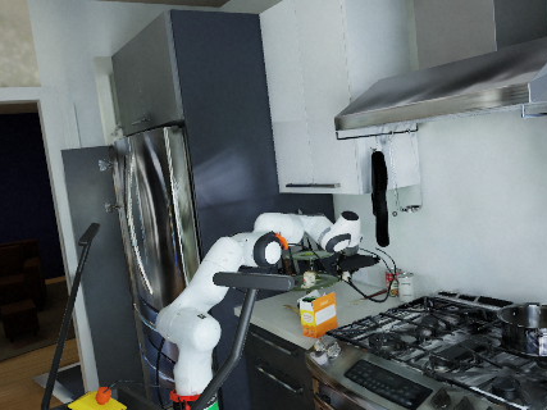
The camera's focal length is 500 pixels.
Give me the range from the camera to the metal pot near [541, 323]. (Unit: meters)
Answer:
~1.58 meters.
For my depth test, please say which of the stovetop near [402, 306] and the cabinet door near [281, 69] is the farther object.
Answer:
The cabinet door.
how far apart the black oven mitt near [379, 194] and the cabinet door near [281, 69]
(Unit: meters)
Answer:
~0.84 meters.
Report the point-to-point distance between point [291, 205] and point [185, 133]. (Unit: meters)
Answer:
~0.64 meters.
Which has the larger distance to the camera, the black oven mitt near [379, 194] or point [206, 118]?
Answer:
Point [206, 118].
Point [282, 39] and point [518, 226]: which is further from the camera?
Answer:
Point [282, 39].
